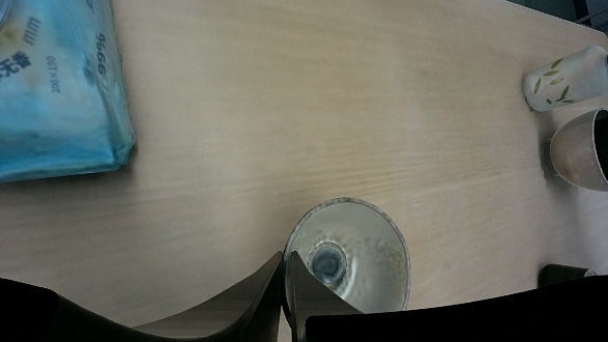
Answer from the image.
The gripper's remaining advance to be level with the light grey bowl located at column 579, row 166 is 19.8 cm.
Laterally, the light grey bowl located at column 579, row 166 lies away from the gripper tips by 37.8 cm to the right.
